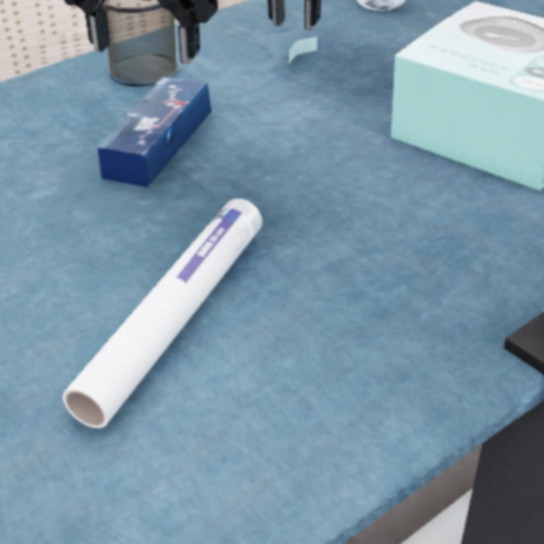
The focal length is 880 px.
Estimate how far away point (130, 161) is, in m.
0.844
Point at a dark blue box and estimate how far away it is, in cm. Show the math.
Pixel: (145, 159)
Opposite edges: (132, 109), (178, 151)
Size in pixels = sqrt((178 - 132)^2 + (151 - 109)^2) = 62 px
True size: about 6.4 cm
Distance = focal length * true size / size in pixels = 880 * 6.4 / 62 = 90.8 cm
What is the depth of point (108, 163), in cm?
85.5
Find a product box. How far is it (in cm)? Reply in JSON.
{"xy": [497, 96], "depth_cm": 80.2}
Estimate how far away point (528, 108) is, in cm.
78.9
